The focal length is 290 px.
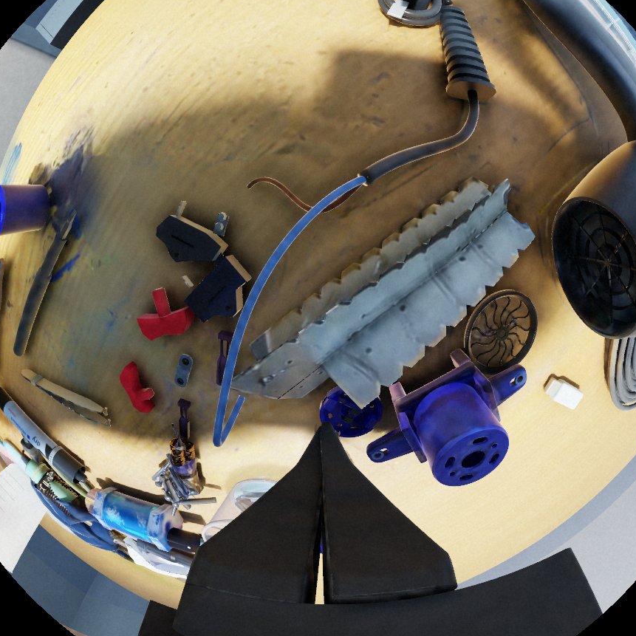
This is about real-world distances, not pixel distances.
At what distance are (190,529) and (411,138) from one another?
0.295 meters

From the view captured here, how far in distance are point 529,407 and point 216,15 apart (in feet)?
0.833

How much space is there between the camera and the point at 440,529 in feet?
0.527

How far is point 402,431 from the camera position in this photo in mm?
97

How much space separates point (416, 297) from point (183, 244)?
0.086m

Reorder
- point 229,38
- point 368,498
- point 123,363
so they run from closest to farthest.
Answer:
point 368,498 < point 229,38 < point 123,363

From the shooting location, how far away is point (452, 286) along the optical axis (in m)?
0.086

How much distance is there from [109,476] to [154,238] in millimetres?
200

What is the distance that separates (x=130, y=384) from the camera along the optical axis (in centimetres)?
11.9

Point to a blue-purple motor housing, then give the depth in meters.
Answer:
[448,405], 0.090 meters

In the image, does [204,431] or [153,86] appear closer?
[153,86]

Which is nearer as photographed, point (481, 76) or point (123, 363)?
point (481, 76)

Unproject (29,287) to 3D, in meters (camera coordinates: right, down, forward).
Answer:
(-0.187, -0.016, 0.116)

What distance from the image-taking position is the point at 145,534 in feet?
0.443

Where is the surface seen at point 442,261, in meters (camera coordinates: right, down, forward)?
(0.041, -0.019, 0.088)

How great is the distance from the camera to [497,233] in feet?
0.275

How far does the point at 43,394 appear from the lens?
0.471 ft

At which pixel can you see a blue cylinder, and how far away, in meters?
[164,525], 0.144 meters

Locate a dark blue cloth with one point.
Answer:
(75, 507)

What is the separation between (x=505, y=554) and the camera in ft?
0.623
